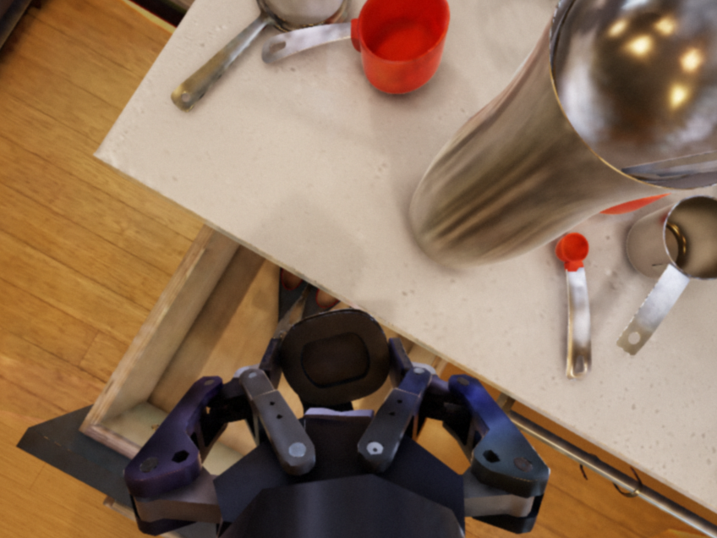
Measure the sideways offset of the red measuring cup located at column 416, row 10 from the jaws. -> 2.4 in to the right
The small steel measuring cup located at column 694, row 237 or the measuring spoon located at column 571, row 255 — which is the hand nearer to? -> the measuring spoon
From the tips of the fingers, how far forward along the approach axis is the red measuring cup located at column 416, row 10? -> 4.8 in
Up or down relative to the camera picture to get the arm pointing at the red measuring cup located at column 416, row 10? -> up
